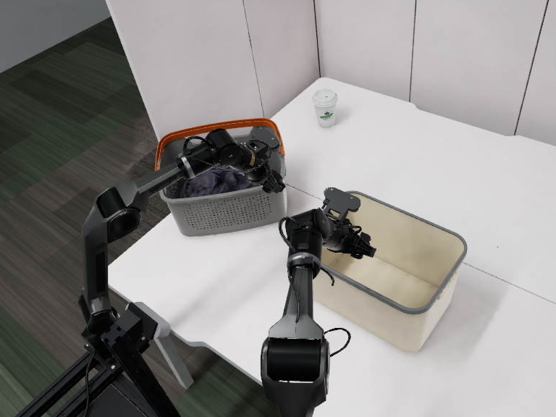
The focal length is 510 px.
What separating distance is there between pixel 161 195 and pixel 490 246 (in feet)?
3.066

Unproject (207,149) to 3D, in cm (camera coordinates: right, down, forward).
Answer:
(-14.8, -12.4, 107.9)

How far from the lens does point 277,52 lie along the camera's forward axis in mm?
1865

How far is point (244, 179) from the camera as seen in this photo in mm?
1562

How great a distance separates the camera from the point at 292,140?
183.2 cm

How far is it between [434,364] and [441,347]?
49mm

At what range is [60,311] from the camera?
2.373 metres

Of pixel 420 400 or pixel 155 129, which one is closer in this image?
pixel 420 400

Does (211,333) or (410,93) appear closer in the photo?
(211,333)

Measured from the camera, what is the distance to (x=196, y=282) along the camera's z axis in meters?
1.436

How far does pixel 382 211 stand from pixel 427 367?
0.388 m

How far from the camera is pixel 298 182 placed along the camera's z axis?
167.4cm

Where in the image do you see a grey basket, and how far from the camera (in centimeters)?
(277, 208), 151.1 centimeters

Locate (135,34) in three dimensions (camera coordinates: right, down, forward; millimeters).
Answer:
(-396, -485, 1434)

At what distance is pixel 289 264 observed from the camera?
82.2 centimetres

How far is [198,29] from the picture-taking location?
1556 millimetres

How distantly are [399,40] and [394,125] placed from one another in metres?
0.320

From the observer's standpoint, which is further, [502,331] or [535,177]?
[535,177]
